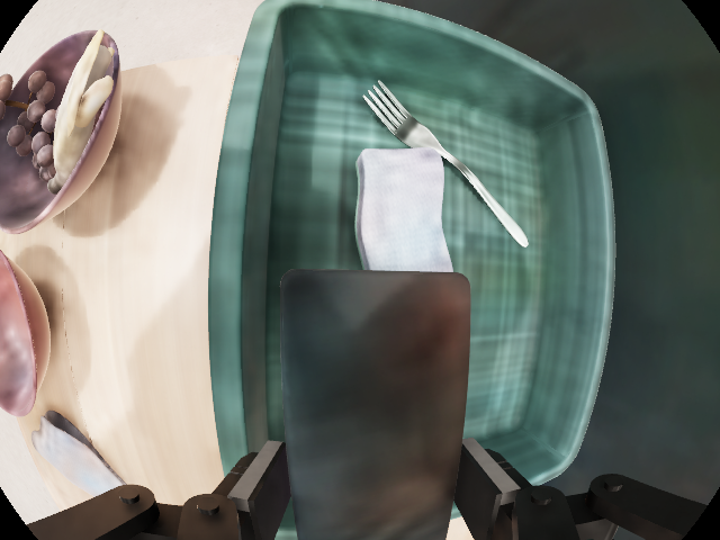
Question: What distance is there between the steel fork at (x=410, y=127) and the grapes at (x=46, y=172)?
Answer: ~29.9 cm

Question: Estimate the distance from the camera to point (x=41, y=245).
Answer: Estimated at 14.4 cm.

Question: How much distance separates the camera from the grapes at (x=46, y=172)?
Answer: It's roughly 12.1 cm from the lens.

Question: Next, the distance between point (x=285, y=154) and point (x=375, y=293).
Answer: ~15.5 cm

Question: how much further is point (x=261, y=27) than point (x=375, y=293) from the cam
Answer: Roughly 3.9 cm farther from the camera.

